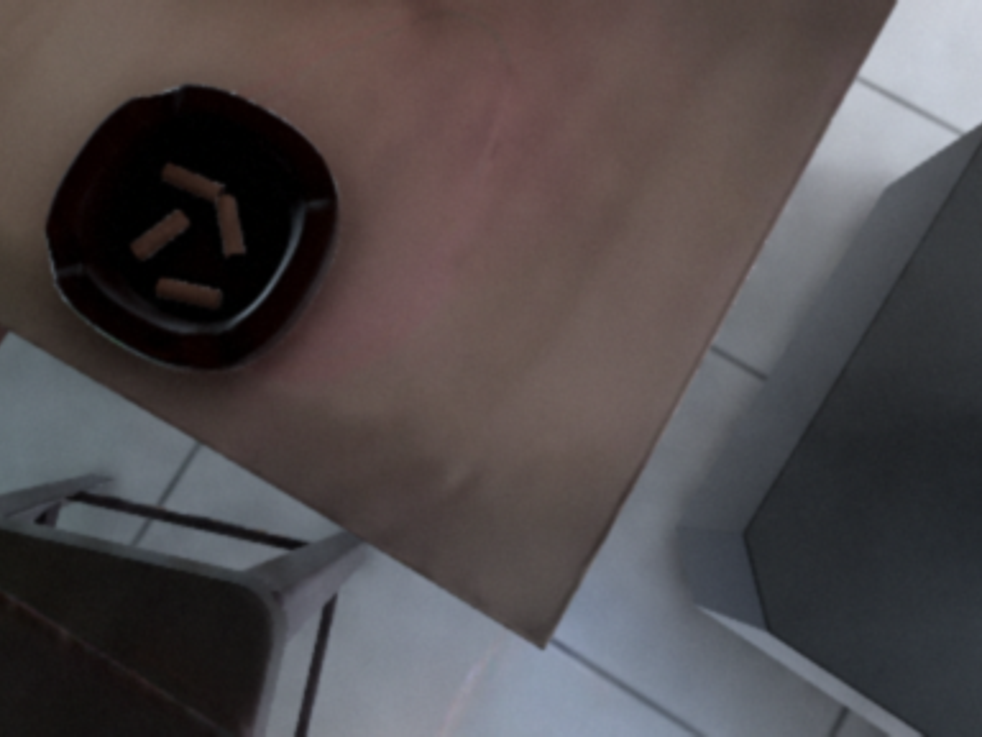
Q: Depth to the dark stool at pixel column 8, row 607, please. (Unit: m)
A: 0.605
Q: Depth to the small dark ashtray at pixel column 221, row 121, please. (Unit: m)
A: 0.320
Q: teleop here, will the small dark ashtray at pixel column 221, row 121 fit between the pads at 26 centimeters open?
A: Yep
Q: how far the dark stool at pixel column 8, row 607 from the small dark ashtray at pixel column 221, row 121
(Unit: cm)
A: 43.6
